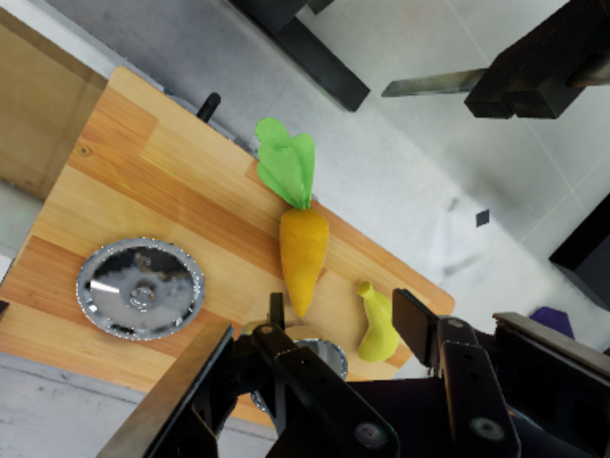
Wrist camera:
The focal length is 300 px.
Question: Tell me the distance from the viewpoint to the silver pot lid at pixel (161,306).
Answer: Around 9.7in

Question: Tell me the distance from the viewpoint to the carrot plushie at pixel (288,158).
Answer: Around 8.6in

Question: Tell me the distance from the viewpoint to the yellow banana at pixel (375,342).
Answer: Around 12.2in

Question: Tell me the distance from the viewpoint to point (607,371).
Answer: Around 3.5in

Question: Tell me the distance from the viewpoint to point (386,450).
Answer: Around 2.4in

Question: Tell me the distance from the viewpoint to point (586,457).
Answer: Around 2.8in

